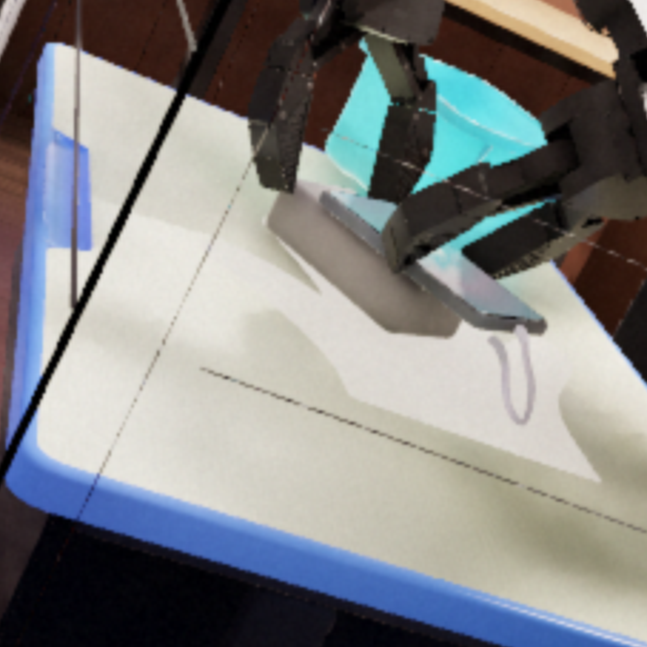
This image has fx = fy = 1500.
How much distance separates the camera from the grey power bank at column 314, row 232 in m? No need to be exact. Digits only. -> 0.96
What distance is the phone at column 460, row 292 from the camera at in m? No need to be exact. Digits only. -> 0.88
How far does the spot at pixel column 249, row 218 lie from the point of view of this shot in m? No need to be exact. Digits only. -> 1.00
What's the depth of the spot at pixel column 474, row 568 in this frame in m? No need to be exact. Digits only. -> 0.68
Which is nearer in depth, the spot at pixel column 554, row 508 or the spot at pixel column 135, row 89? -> spot at pixel column 554, row 508
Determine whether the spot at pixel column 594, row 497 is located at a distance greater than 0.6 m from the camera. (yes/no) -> Yes.
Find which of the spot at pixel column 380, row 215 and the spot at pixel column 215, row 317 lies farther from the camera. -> spot at pixel column 380, row 215
